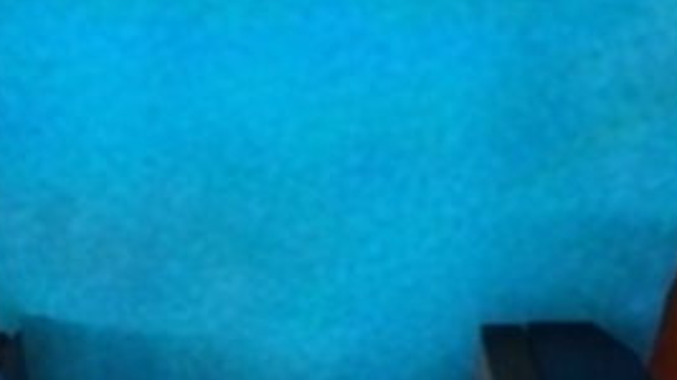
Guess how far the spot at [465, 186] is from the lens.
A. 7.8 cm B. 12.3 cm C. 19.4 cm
B. 12.3 cm

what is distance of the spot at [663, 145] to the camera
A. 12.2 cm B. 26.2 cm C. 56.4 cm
A. 12.2 cm

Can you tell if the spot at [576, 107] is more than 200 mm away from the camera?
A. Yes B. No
B. No

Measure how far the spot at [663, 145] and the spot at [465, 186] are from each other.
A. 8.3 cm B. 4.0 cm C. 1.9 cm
C. 1.9 cm

